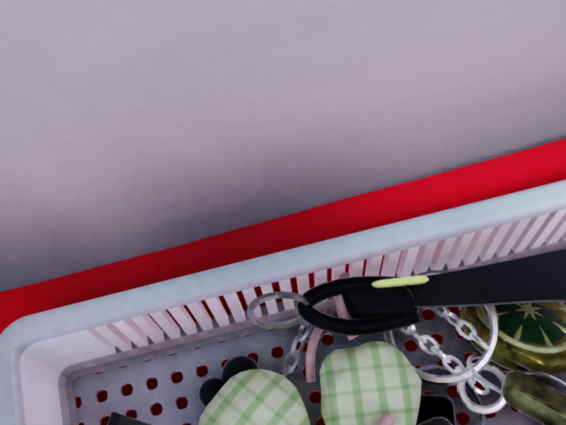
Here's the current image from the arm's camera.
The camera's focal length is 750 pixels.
Operator: How far into the scene is the keychain located at (555,273), counting from the camera (cm)?
Robot: ~23.9 centimetres.
Operator: Find the distance between the spot at pixel (443,259) and the camera. Give it in cm.
Robot: ~25.5 centimetres.
Operator: What is the distance between the camera and the spot at pixel (364,132) (cm)?
Robot: ~27.4 centimetres.
Operator: Depth estimate for the spot at pixel (457,238), please. Give it in cm.
Robot: ~24.6 centimetres.
